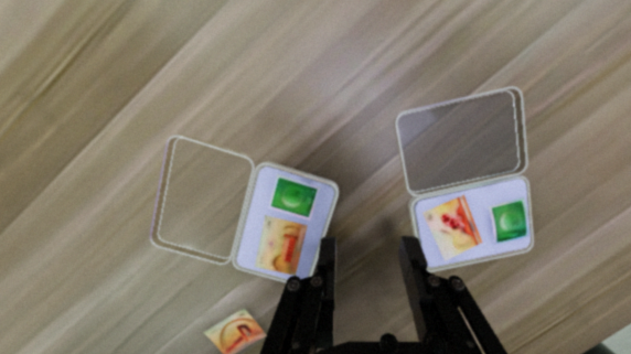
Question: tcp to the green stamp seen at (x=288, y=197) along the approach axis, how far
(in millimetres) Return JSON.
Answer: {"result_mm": 36}

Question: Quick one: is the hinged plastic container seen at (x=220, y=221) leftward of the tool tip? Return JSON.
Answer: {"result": true}

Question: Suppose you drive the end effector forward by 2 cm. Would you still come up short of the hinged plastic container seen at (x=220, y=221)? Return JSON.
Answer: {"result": true}

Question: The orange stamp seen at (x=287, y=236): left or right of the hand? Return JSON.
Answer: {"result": "left"}

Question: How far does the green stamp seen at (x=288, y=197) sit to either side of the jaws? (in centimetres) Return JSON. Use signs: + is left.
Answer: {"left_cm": 5.1}

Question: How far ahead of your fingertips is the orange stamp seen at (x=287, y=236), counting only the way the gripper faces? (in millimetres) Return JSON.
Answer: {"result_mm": 26}

